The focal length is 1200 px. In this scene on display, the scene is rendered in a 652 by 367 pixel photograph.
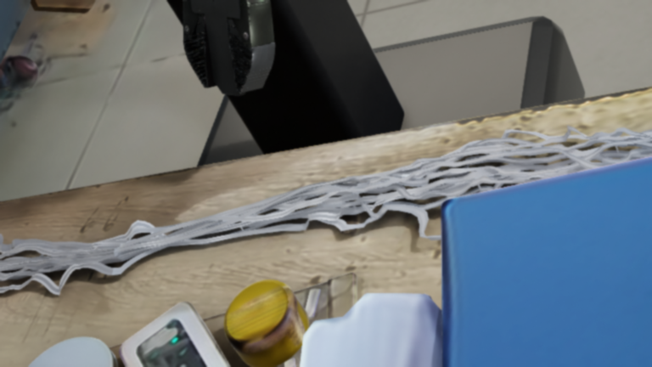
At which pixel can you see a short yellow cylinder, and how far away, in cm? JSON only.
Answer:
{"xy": [271, 313], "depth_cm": 79.2}

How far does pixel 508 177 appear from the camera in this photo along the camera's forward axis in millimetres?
817

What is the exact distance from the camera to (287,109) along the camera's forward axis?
1565mm

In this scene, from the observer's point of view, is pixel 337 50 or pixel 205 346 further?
pixel 337 50

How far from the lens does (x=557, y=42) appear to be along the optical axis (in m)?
1.75

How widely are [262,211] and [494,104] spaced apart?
32.29 inches

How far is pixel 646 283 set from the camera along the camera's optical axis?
18.80 inches

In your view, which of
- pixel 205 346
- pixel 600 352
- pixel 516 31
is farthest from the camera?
pixel 516 31

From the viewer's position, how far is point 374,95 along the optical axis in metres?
1.65

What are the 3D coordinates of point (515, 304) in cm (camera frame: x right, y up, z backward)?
(7.9, -5.0, -49.8)

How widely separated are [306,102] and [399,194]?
0.71m

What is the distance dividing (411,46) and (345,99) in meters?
0.33

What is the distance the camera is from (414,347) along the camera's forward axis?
0.51 meters

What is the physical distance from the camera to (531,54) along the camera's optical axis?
5.628 feet

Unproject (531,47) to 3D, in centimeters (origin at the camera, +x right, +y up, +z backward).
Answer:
(29.6, 19.4, -172.5)

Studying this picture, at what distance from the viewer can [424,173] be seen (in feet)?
2.81

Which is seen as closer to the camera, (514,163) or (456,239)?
(456,239)

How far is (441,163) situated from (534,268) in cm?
34.7
